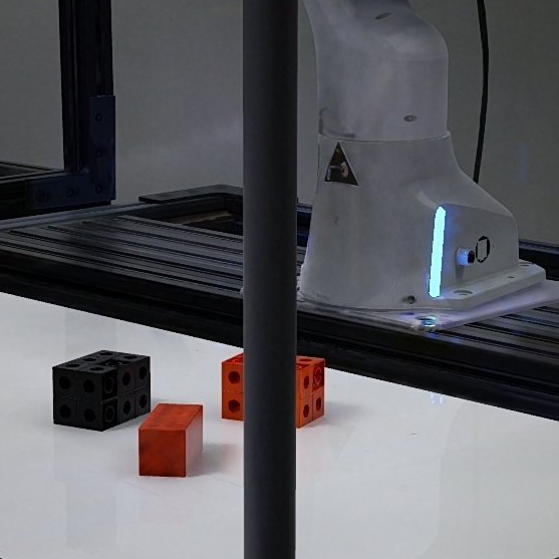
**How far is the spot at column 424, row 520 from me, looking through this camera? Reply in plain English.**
I'd say 105 centimeters.

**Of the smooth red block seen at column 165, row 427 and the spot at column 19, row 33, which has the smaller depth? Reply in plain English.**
Closer: the smooth red block seen at column 165, row 427

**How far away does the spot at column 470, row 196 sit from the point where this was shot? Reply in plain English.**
Somewhere near 164 centimeters.

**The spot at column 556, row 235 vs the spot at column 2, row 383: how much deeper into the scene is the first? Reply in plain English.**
Roughly 88 centimeters farther from the camera.

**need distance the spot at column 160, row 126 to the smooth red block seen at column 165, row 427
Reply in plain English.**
It comes to 160 centimeters.

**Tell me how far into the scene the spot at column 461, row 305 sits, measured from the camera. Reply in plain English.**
Approximately 160 centimeters.

